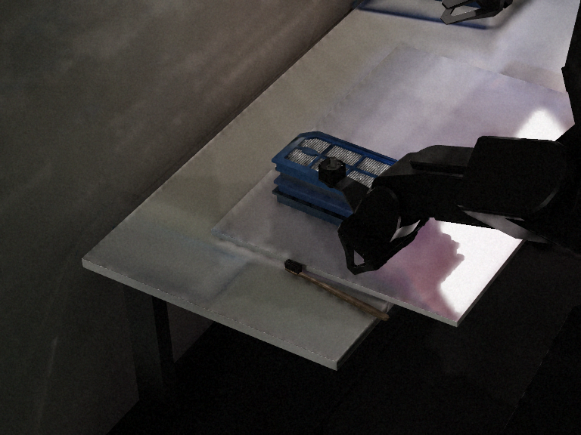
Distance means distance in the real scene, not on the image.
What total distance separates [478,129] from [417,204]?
1.649ft

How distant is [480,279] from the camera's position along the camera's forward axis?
2.192m

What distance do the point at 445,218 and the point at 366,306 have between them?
26.6 centimetres

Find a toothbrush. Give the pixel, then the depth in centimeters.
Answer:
(369, 309), 216.2 centimeters

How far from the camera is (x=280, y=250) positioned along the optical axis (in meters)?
2.256

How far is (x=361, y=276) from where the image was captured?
220.7 cm

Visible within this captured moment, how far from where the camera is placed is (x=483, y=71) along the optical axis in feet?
8.382

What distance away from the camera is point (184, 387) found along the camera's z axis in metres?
2.542

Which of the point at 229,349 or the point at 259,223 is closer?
the point at 259,223

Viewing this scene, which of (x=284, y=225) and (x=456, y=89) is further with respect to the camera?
(x=456, y=89)

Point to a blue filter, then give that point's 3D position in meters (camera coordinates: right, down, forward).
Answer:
[312,208], at (0.030, -0.012, 2.293)

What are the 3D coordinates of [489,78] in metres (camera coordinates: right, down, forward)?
(0.294, -0.205, 2.539)

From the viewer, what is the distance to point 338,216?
7.468 ft

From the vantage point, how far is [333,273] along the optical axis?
87.23 inches

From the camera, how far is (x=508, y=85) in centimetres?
252.3

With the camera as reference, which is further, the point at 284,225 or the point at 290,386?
the point at 290,386

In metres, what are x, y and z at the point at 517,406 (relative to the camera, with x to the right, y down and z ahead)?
(0.357, 0.297, 2.691)

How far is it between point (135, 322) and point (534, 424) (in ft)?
2.212

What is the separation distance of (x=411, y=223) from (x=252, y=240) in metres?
0.317
